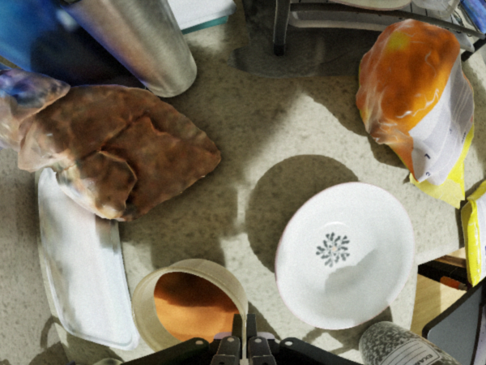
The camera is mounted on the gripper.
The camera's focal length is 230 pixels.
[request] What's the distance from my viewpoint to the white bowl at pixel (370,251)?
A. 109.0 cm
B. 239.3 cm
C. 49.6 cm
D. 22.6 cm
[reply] D
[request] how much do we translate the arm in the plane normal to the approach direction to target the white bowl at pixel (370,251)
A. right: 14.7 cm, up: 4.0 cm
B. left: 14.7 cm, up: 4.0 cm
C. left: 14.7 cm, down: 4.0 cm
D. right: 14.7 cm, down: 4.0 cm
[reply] A
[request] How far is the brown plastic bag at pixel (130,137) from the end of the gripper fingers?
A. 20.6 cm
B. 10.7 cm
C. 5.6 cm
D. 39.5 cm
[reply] A
